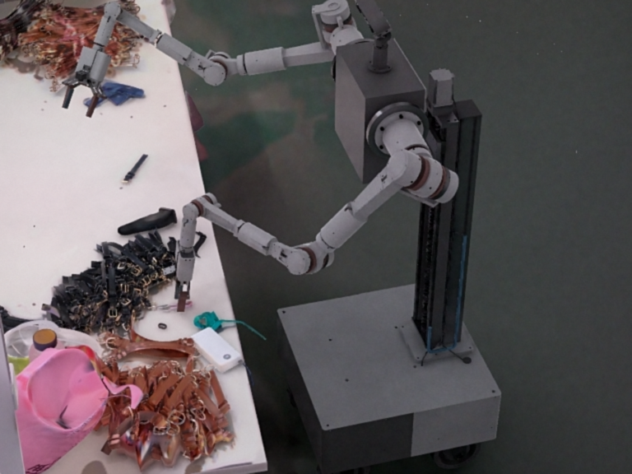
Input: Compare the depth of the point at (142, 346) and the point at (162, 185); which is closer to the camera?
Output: The point at (142, 346) is in front.
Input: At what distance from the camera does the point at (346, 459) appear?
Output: Its depth is about 413 cm.
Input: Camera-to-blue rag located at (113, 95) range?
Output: Close to 471 cm.
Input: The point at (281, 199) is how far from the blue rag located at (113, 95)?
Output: Roughly 107 cm in a straight line.
